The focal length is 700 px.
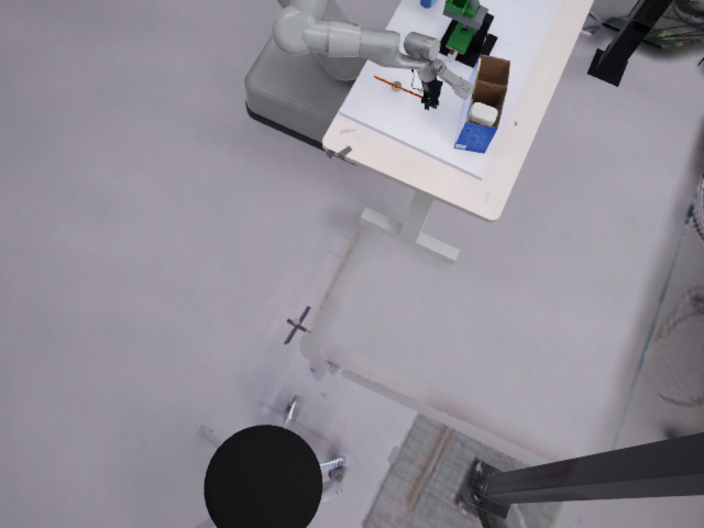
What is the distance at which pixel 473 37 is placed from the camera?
2345 mm

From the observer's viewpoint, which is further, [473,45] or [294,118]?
[294,118]

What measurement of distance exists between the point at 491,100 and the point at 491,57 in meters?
0.129

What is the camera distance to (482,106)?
80.32 inches

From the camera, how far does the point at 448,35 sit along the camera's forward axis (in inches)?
92.18

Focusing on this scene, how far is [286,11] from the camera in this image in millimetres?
1830

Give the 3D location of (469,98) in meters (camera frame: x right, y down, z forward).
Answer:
(0.357, -0.505, 2.140)

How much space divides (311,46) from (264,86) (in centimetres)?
88.3

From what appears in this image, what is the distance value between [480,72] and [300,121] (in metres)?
0.805

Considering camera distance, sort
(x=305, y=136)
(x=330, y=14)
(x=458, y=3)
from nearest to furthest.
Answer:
(x=458, y=3)
(x=330, y=14)
(x=305, y=136)

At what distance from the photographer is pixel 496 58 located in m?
2.146

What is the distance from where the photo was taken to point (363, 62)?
8.600 ft

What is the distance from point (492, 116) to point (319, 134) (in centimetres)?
91.6

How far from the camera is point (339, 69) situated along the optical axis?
2614 millimetres

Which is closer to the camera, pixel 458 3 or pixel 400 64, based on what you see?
pixel 400 64

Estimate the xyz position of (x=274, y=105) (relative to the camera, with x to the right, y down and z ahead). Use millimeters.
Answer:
(-301, -618, 2726)

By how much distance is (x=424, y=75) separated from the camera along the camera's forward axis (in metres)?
1.966
